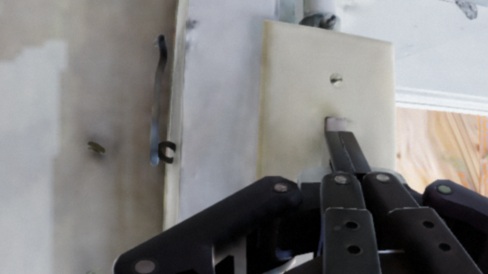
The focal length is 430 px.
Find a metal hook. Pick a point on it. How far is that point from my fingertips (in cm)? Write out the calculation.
Where the fingertips would meet: at (335, 153), depth: about 17.2 cm
Metal hook: at (155, 101), depth: about 19.9 cm
Ahead = object depth - fingertip depth = 19.9 - 17.2 = 2.7 cm
Right of the fingertips: about -7.9 cm
Down from the fingertips: about -2.5 cm
Straight-line distance = sqrt(ahead^2 + right^2 + down^2) = sqrt(2.7^2 + (-7.9)^2 + (-2.5)^2) = 8.7 cm
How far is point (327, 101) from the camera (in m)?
0.189
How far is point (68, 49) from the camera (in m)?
0.239
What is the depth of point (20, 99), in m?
0.230
